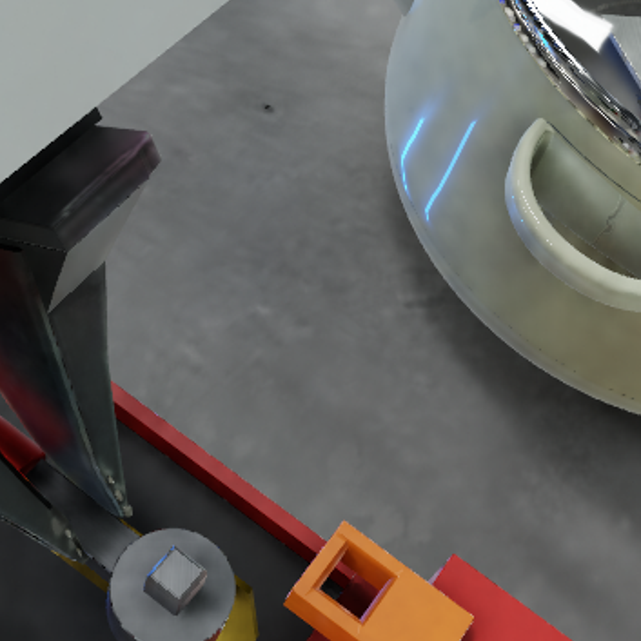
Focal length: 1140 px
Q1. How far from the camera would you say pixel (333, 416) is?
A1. I'd estimate 16.3 inches.

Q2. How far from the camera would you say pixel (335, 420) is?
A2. I'd estimate 16.2 inches.

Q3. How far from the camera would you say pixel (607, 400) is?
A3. I'd estimate 16.0 inches.

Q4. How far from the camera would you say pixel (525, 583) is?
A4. I'd estimate 15.5 inches.

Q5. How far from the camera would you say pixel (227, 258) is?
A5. I'd estimate 17.2 inches.

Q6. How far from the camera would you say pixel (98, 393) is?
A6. I'd estimate 8.8 inches.

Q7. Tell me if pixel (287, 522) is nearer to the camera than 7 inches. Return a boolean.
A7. False

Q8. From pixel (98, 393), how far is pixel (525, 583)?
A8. I'd say 8.7 inches.

